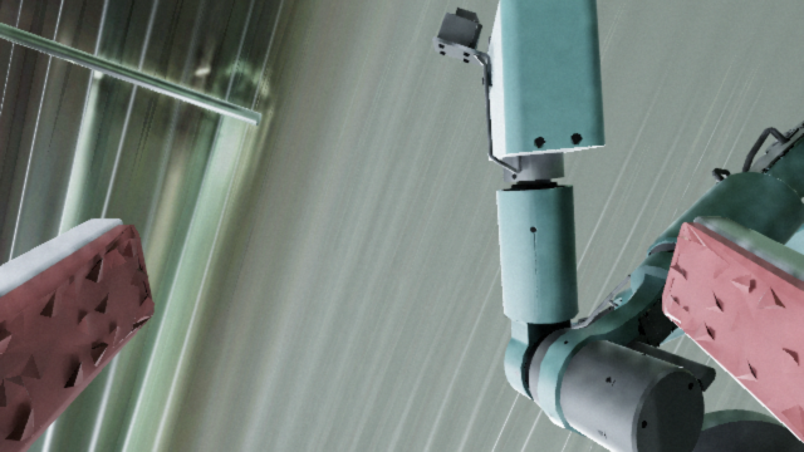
**Distance the end effector must still advance to come level with the point at (584, 419)? A rough figure will do.**
0.11 m

**The point at (515, 338) is to the right of the end effector, true? Return a boolean.**
true

**In the left-right direction, how far is the point at (584, 419) from the fingers? A rough figure will do.**
right 0.09 m

**In which direction and by how much should the end effector translate sideways to align with the point at (700, 421)? A rough figure will do.**
right 0.15 m

**Given the gripper's current pointing direction, how far ahead of the fingertips is the point at (515, 338)? A rough figure will do.**
0.18 m

**Identify whether the end effector should move up or down in the wrist image to point at the point at (700, 421).**
down

**find the forward offset of the point at (700, 421) from the fingertips along the approach axis
A rough figure will do.**
0.11 m

